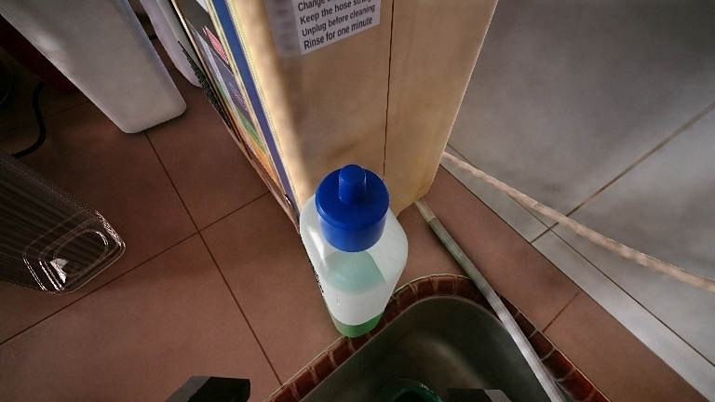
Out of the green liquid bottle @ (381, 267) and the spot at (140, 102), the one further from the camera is the spot at (140, 102).
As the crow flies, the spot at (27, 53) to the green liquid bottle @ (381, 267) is 0.55 metres.
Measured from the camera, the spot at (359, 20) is 0.11 metres away.
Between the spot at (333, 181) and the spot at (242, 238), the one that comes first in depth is the spot at (333, 181).
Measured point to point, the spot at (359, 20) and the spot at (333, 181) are 0.06 metres apart.
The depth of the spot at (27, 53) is 0.38 metres.
